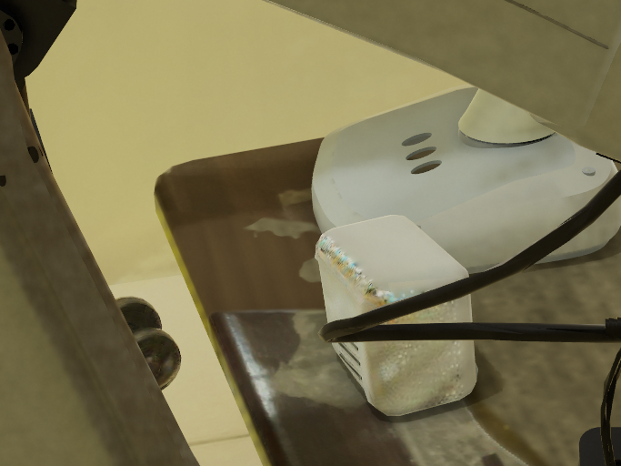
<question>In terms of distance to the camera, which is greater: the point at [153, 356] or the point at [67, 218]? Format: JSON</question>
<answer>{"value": "point at [153, 356]"}</answer>
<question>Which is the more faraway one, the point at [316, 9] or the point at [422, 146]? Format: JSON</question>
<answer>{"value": "point at [422, 146]"}</answer>
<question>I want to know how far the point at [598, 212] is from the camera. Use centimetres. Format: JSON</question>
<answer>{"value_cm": 49.4}</answer>
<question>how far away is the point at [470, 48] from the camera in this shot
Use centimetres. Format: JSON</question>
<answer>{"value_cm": 42.3}</answer>
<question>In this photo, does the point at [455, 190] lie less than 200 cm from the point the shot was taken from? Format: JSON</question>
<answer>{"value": true}</answer>
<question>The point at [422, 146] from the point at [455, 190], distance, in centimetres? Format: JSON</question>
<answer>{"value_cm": 5.6}</answer>
